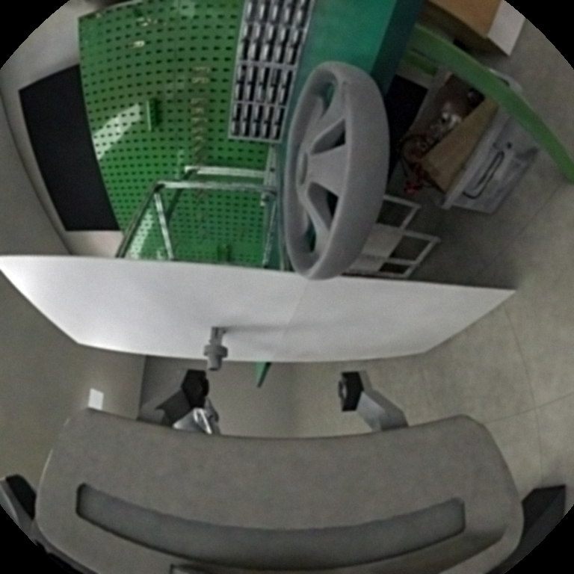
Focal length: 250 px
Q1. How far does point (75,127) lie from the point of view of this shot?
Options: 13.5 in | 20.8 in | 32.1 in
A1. 32.1 in

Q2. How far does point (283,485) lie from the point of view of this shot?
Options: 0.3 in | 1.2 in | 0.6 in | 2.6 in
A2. 2.6 in

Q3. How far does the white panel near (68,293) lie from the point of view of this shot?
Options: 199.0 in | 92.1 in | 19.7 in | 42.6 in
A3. 19.7 in

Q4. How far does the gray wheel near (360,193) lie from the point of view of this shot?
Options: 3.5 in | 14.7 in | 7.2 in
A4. 7.2 in

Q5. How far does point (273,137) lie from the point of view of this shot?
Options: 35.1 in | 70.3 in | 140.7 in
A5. 35.1 in

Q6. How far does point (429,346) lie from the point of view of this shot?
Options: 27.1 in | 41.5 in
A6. 41.5 in

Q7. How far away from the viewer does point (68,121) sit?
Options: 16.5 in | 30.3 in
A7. 30.3 in

